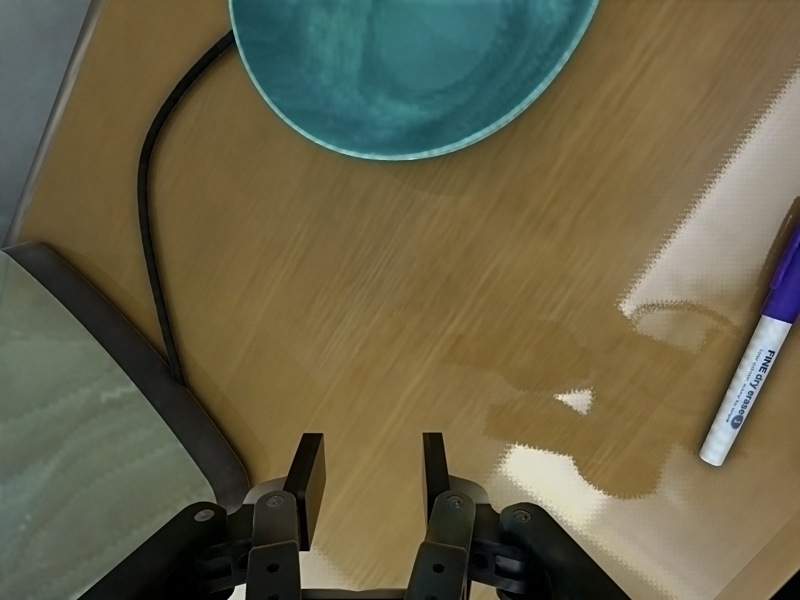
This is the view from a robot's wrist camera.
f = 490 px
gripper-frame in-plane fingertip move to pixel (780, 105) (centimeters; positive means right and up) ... [18.6, 13.6]
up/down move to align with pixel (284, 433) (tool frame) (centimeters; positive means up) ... -6.2
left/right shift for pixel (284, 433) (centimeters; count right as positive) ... -6.6
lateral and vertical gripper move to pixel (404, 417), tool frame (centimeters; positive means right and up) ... [1.3, -3.8]
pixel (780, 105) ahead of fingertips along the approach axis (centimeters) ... 7.2
